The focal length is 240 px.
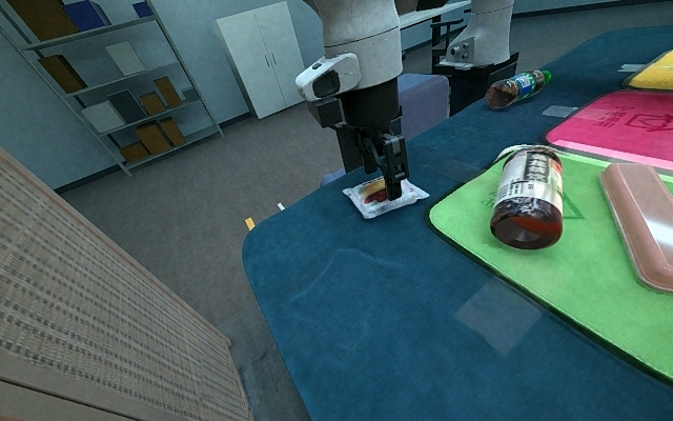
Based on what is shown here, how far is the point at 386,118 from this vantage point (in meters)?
0.308

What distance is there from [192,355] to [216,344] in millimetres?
238

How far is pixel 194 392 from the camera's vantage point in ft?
1.956

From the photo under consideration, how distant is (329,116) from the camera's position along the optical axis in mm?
279

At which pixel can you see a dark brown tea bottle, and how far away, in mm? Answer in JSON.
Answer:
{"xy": [534, 194], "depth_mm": 273}

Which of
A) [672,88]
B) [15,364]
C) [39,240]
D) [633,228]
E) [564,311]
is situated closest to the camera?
[564,311]

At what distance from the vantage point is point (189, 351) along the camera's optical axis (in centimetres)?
70.6

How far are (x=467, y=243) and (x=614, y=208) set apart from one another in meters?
0.177

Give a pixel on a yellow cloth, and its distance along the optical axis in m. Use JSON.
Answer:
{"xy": [664, 80], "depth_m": 0.513}

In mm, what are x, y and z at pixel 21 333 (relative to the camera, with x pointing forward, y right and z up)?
(320, -412, -160)

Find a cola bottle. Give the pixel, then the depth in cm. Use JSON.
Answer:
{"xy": [528, 85], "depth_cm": 55.8}

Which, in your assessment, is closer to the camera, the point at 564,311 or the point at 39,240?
the point at 564,311

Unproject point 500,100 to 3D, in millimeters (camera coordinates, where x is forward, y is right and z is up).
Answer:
(566, 378, 254)

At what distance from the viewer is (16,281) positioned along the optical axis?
0.358 m

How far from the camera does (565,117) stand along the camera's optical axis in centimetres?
49.3

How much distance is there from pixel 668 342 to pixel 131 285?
926 millimetres

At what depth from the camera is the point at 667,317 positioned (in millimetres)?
216

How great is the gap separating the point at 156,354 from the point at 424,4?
0.815 meters

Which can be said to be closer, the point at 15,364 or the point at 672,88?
the point at 15,364

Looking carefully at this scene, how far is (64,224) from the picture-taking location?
1.786 feet
